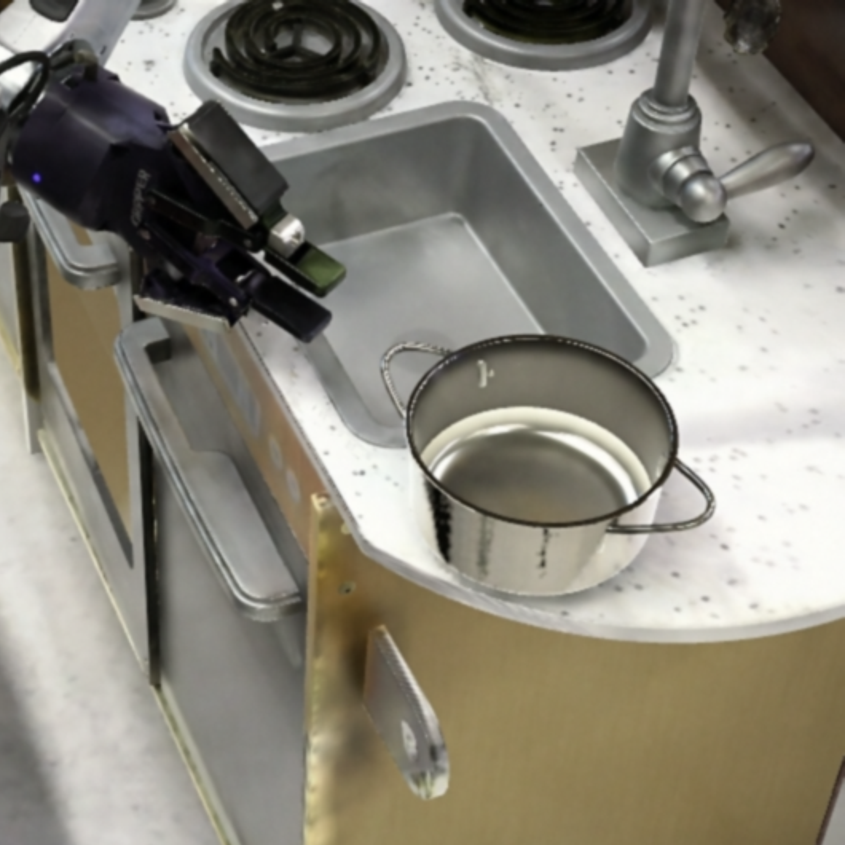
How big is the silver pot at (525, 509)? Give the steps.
True size ≈ 13.0 cm
Opposite edges: (410, 484), (677, 425)
Size in pixels = √((677 - 410)² + (484 - 425)²) = 273 px
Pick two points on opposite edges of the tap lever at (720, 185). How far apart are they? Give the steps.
True size ≈ 7.3 cm
Opposite edges: (664, 194), (800, 173)
Size in pixels = √((800 - 664)² + (194 - 173)²) = 138 px
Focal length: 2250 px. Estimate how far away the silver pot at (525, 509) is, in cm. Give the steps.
Distance = focal length × true size / size in pixels = 2250 × 13.0 / 273 = 107.1 cm
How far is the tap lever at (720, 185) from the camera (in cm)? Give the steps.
Distance = focal length × true size / size in pixels = 2250 × 7.3 / 138 = 119.0 cm
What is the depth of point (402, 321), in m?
1.305
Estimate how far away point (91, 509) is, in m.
1.775
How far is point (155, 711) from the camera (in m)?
1.737
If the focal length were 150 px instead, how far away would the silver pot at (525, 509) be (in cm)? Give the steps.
Distance = focal length × true size / size in pixels = 150 × 13.0 / 273 = 7.1 cm
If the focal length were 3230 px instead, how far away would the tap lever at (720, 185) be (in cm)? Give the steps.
Distance = focal length × true size / size in pixels = 3230 × 7.3 / 138 = 170.9 cm
